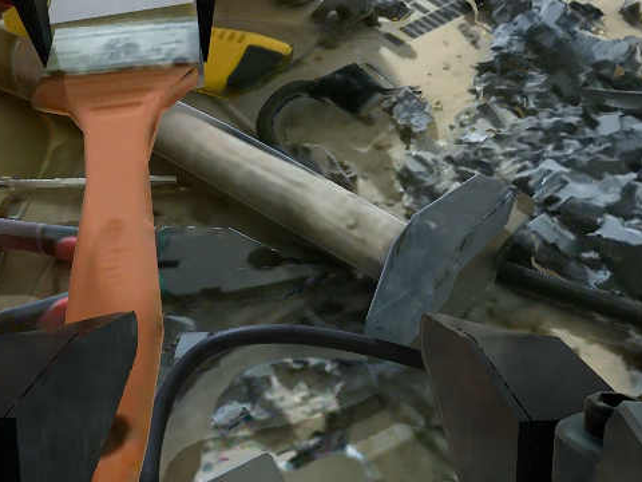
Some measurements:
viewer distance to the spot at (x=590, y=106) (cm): 38.3
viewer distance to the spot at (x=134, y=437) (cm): 15.6
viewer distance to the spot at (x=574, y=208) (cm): 33.6
